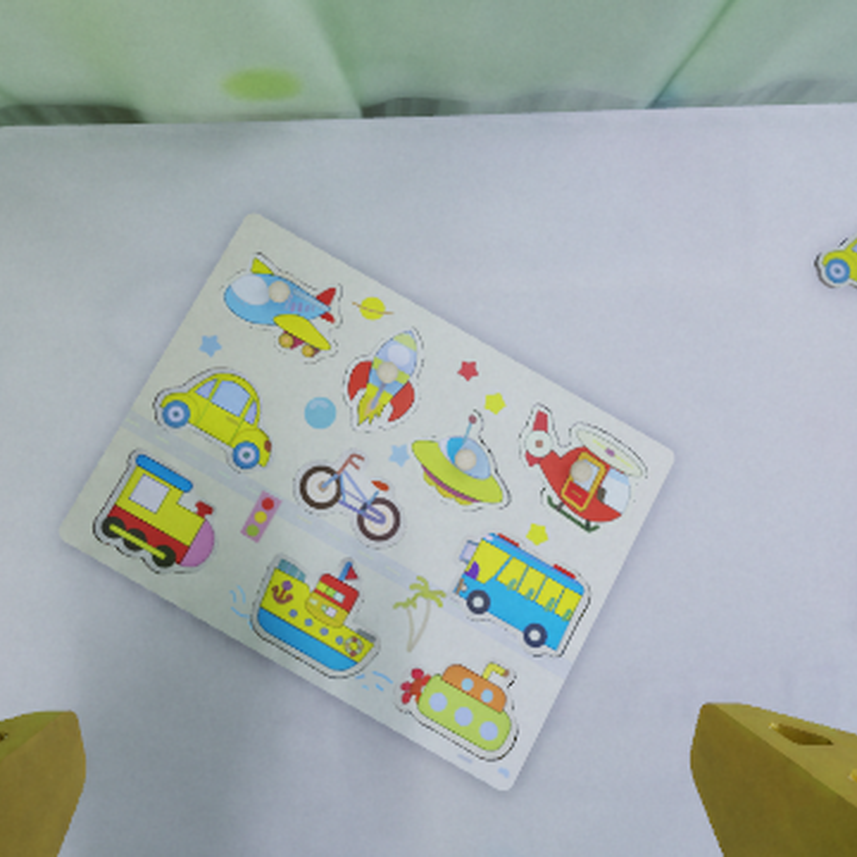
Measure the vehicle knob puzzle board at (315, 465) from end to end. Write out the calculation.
True size ≈ 29.8 cm
Opposite edges: (152, 372), (592, 624)
Size in the image = √((592 − 152)² + (624 − 372)²) = 507 px
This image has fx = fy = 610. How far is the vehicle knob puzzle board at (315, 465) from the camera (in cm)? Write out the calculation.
Distance = focal length × true size / size in the image = 610 × 29.8 / 507 = 35.9 cm
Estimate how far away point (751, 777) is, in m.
0.081
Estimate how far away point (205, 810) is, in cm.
34.2
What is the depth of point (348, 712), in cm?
35.0
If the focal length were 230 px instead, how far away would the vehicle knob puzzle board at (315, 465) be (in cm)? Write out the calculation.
Distance = focal length × true size / size in the image = 230 × 29.8 / 507 = 13.5 cm
